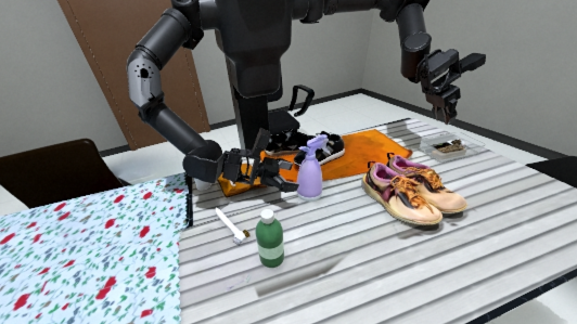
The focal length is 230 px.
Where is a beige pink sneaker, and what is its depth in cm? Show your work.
Position in the image: (400, 193)
Endpoints: (391, 216), (411, 178)
Span in the image = sqrt((411 - 391)^2 + (216 - 178)^2) = 43 px
Actual span: about 11.7 cm
Distance = focal length * actual span / span in the image = 230 * 11.7 / 43 = 62.6 cm
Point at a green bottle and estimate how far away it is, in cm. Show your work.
Position in the image: (268, 251)
Endpoints: (256, 239), (282, 237)
Span in the image = sqrt((282 - 256)^2 + (239 - 237)^2) = 26 px
Actual span: about 6.0 cm
Distance = focal length * actual span / span in the image = 230 * 6.0 / 26 = 53.1 cm
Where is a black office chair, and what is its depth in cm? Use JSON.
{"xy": [282, 118], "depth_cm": 213.3}
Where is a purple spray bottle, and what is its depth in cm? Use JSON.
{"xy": [313, 186], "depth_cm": 71.9}
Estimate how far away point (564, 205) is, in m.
0.652
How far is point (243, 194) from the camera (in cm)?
81.6
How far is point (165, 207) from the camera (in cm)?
79.2
